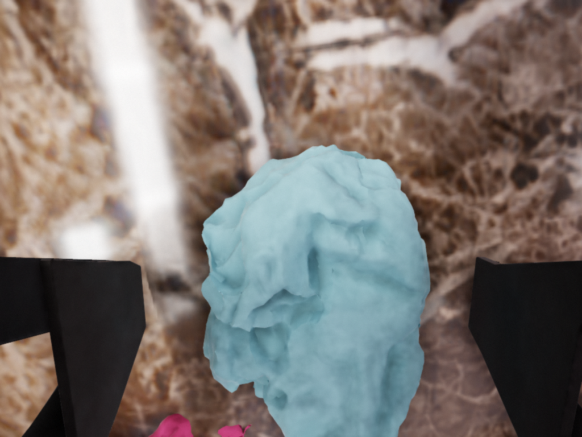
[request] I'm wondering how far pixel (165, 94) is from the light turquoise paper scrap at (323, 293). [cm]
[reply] ~5.2 centimeters
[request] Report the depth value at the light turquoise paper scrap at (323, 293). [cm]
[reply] ~7.9 centimeters
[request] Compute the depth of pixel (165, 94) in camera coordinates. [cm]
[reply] ~8.8 centimeters
